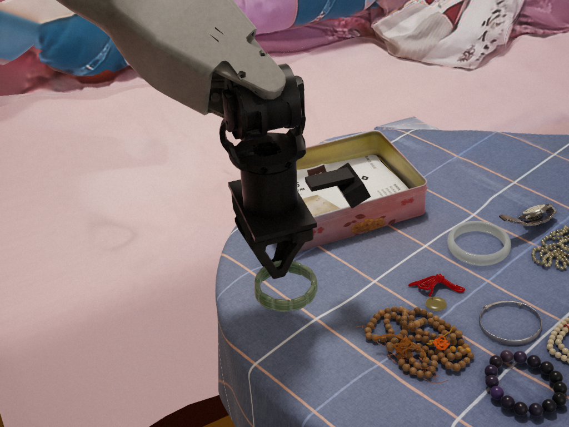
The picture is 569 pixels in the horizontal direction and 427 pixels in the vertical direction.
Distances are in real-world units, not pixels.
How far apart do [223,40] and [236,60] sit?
23mm

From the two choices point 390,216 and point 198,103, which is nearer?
point 198,103

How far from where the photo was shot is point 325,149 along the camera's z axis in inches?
42.76

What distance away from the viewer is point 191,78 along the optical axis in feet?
2.33

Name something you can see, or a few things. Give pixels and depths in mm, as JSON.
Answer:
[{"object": "green jade bracelet", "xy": [279, 304], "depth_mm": 812}, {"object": "silver bangle", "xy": [503, 340], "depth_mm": 826}, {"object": "silver metal watch", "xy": [532, 212], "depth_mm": 972}, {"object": "pale jade bangle", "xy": [487, 261], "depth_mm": 919}, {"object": "purple bead bracelet", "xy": [535, 411], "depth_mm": 743}, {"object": "pink tin box", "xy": [359, 216], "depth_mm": 974}]

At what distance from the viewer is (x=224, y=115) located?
2.418ft

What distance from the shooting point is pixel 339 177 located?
2.673 ft

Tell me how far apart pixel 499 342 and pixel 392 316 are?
0.12m

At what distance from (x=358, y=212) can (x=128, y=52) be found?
1.196 ft

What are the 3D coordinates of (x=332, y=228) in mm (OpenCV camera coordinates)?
(60, 19, 970)

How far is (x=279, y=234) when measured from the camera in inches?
30.39

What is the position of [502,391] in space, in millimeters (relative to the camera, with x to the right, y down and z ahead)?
(214, 175, 763)

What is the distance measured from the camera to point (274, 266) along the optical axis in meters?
0.85

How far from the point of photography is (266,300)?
81.6cm

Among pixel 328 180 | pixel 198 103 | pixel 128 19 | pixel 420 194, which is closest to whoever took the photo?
pixel 128 19

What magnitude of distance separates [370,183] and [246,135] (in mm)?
383

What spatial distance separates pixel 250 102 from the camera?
701mm

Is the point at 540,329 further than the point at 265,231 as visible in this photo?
Yes
